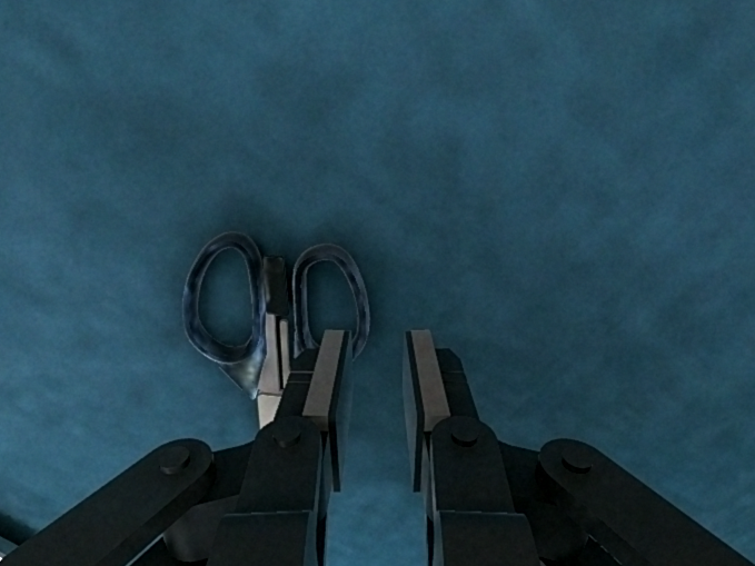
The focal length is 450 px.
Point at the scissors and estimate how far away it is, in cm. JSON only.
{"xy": [250, 379], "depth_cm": 16.8}
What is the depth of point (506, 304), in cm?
16.2
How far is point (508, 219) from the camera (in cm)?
14.6
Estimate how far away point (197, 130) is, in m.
0.133
